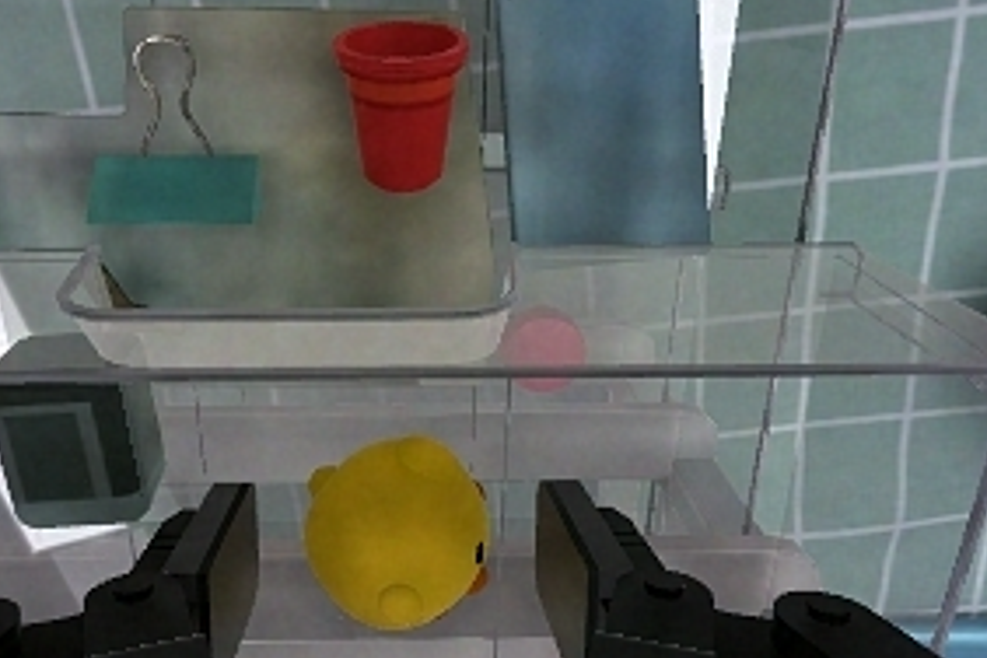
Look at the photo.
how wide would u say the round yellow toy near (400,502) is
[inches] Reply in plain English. The round yellow toy near (400,502) measures 1.3 inches across.
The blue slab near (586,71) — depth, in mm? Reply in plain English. The blue slab near (586,71) lies at roughly 187 millimetres from the camera.
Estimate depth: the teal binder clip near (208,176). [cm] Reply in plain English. The camera sees the teal binder clip near (208,176) at a depth of 19.5 centimetres.
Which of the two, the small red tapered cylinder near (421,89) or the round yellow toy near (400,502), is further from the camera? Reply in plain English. Measured from the camera, the farther of the small red tapered cylinder near (421,89) and the round yellow toy near (400,502) is the small red tapered cylinder.
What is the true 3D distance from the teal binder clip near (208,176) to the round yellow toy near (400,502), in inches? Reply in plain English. The round yellow toy near (400,502) lies at a distance from the teal binder clip near (208,176) of about 3.7 inches.
